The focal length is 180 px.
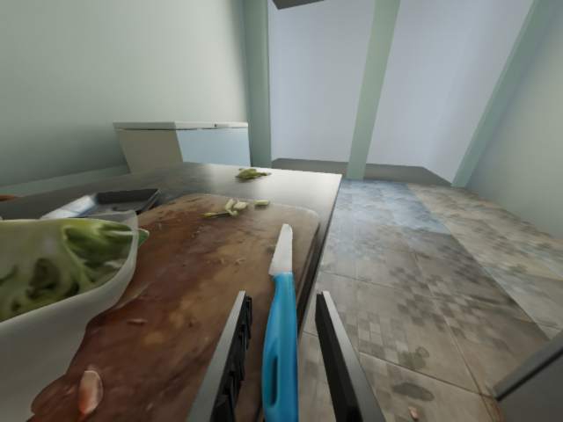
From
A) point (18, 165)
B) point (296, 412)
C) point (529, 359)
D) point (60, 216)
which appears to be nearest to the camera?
point (296, 412)

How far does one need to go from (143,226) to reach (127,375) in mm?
199

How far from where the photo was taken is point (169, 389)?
0.320 feet

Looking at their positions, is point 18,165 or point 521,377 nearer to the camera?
point 521,377

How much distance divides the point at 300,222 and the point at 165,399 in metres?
0.208

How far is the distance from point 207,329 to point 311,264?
132 millimetres

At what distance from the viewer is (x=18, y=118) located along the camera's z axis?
1.079 metres

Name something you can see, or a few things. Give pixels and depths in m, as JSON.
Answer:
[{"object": "paring knife", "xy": [278, 406], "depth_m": 0.084}]

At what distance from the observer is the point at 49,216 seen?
28.8cm

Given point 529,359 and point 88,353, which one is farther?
point 529,359

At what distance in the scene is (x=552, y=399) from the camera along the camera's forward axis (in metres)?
0.485

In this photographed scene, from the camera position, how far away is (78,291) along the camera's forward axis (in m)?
0.134

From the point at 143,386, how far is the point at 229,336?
0.078 metres

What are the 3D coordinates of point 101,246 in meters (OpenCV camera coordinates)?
(-0.151, 0.030, 0.147)

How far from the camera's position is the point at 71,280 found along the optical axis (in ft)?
0.447

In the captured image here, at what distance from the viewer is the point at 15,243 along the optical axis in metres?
0.123

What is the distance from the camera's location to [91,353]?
11.2 cm

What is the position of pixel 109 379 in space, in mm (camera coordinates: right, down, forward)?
(-99, 97, 101)
